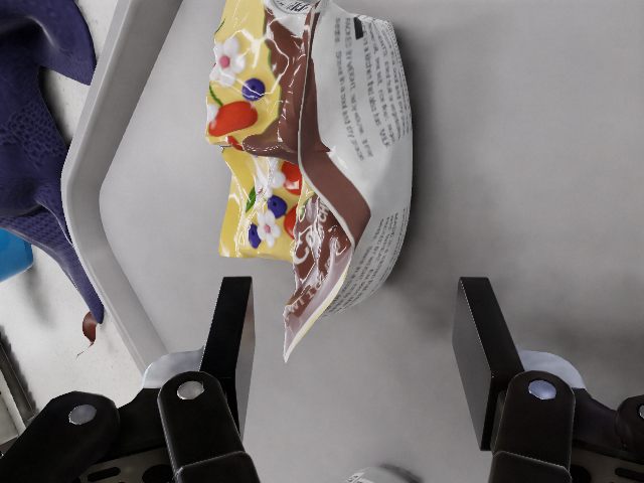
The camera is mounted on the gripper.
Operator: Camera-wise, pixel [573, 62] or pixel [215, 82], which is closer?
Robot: pixel [573, 62]
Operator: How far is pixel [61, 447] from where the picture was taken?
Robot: 11.3cm
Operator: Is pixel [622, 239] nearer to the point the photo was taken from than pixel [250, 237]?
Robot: yes
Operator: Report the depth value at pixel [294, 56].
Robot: 22.8cm
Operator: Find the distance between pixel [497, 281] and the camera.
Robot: 21.8cm
